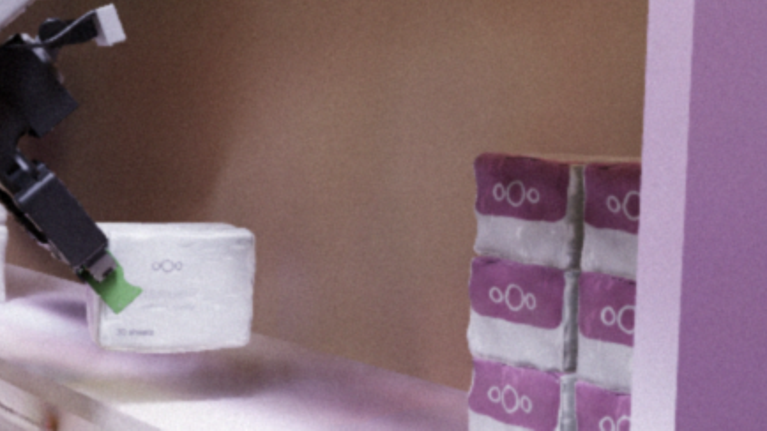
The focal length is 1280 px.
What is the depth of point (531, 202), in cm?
70.6
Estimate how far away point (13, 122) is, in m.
0.774
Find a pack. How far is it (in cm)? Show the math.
Location: (207, 281)
Endpoints: (170, 224), (170, 351)
Size in the image = 351 - 224 = 127 px
Physical size: about 8.2 cm
Distance from the camera = focal length * physical size / size in the image = 1280 * 8.2 / 127 = 82.6 cm
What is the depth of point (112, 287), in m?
0.801
